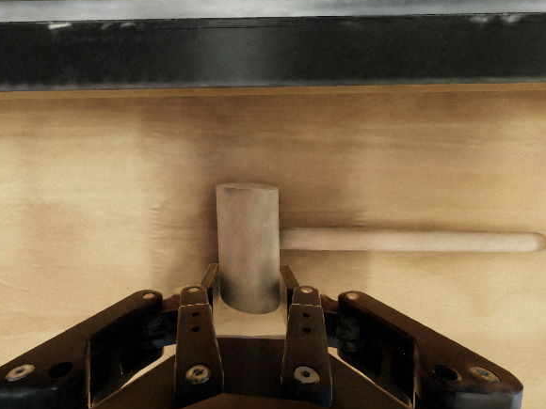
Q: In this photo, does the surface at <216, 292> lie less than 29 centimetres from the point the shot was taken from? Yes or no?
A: Yes.
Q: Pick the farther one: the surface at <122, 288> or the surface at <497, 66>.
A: The surface at <122, 288>.
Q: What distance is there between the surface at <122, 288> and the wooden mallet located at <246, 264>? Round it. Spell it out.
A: Nine centimetres.
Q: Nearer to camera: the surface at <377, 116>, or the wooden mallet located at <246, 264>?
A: The wooden mallet located at <246, 264>.
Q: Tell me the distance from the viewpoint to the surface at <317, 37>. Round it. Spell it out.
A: Eleven centimetres.
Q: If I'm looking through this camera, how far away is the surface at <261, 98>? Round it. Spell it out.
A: Sixteen centimetres.
